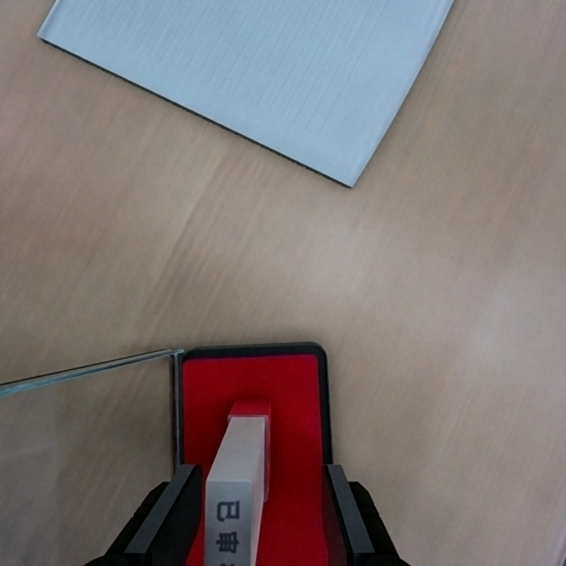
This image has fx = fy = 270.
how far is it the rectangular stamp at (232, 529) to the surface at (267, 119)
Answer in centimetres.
18.5

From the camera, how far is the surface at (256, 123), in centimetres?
15.8

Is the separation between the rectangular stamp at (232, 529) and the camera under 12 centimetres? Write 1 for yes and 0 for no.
1

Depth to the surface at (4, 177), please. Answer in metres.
0.160

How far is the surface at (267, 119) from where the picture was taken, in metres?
0.159

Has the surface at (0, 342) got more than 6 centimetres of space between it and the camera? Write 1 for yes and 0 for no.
1

